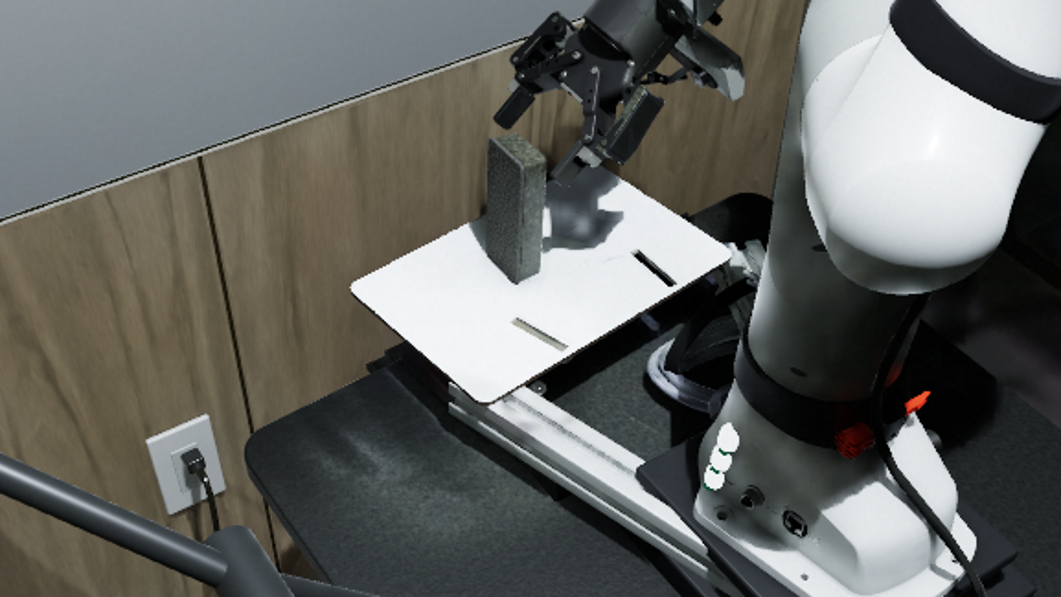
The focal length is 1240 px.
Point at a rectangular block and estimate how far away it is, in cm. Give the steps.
Pixel: (523, 184)
Edges: (514, 284), (517, 134)
Size in the image = sqrt((517 - 514)^2 + (284 - 134)^2) = 150 px
Physical size: about 13.4 cm
Depth = focal length * physical size / size in the image = 1240 * 13.4 / 150 = 110.8 cm
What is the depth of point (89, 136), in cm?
122.3
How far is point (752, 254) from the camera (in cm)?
115.7
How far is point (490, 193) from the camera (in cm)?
109.5
